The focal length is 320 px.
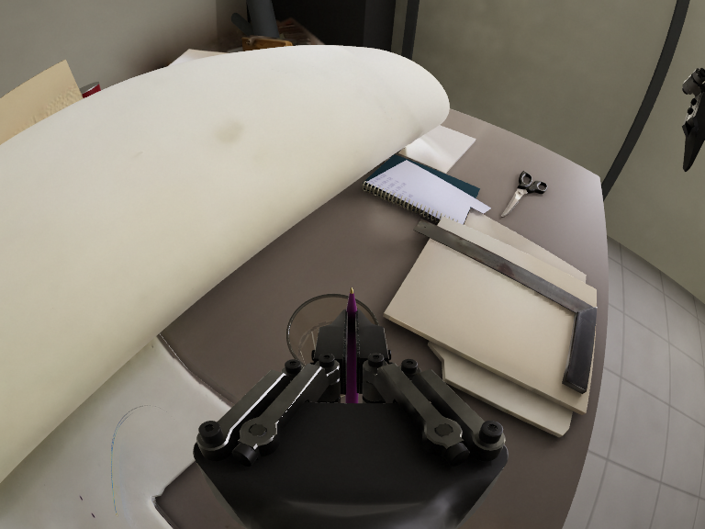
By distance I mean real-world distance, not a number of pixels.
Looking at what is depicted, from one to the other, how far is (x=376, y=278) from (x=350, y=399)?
30.5cm

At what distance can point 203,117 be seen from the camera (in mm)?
291

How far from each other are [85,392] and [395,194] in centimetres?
58.6

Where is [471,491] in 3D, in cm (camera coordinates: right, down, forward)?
(3.1, 5.9, 6.4)

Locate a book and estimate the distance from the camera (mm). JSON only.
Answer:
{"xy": [453, 180], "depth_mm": 646}

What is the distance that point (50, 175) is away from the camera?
18.4 centimetres

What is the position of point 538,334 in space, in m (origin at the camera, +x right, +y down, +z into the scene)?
(0.272, 0.103, 0.403)

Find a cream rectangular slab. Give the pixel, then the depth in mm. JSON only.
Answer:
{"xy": [444, 279], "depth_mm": 461}

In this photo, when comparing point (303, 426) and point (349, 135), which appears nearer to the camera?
point (303, 426)

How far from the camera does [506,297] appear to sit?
44.5 cm

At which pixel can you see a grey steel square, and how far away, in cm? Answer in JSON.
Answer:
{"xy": [579, 376], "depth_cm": 34.7}

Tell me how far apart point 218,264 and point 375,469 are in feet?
1.097

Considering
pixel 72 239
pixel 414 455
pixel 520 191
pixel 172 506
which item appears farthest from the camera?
pixel 520 191

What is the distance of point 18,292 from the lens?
0.159 metres

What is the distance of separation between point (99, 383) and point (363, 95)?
0.556 m

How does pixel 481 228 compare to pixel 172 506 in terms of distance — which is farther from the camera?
pixel 481 228

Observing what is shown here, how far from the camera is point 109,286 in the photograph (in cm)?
23.2

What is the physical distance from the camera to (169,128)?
26.5cm

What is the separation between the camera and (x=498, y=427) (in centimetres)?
7.2

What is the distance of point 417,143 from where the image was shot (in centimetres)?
75.6

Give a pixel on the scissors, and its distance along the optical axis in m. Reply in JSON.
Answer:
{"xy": [517, 197], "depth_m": 0.642}

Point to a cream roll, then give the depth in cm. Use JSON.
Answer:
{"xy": [233, 150], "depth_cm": 31.5}
